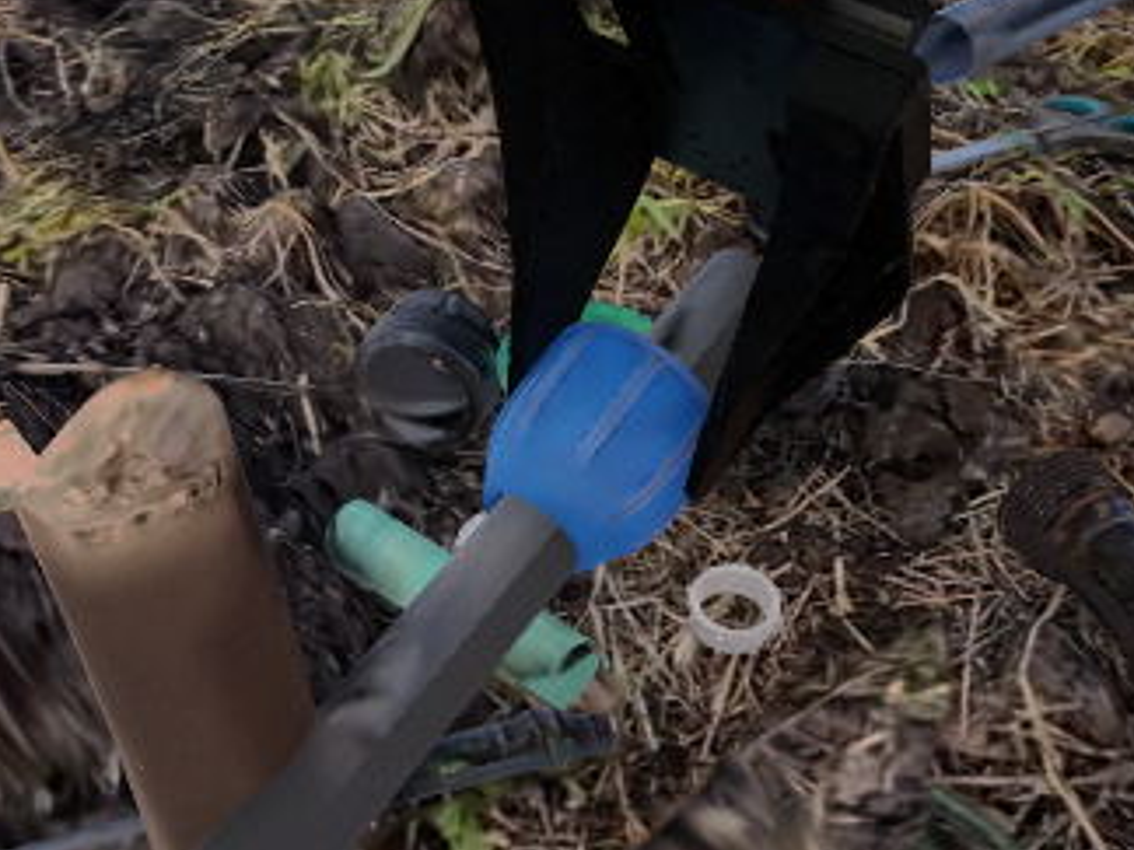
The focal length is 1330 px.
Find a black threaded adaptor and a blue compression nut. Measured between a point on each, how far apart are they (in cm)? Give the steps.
Black threaded adaptor: pixel (474, 341), depth ≈ 52.1 cm
Blue compression nut: pixel (568, 459), depth ≈ 32.2 cm
Difference across the image ≈ 8.2 cm
Depth difference = 52.1 - 32.2 = 19.9 cm
Total distance = sqrt(difference across the image^2 + depth difference^2) = sqrt(8.2^2 + 19.9^2) = 21.5 cm
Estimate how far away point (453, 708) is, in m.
0.313
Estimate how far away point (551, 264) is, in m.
0.336
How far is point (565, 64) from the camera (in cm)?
31.0
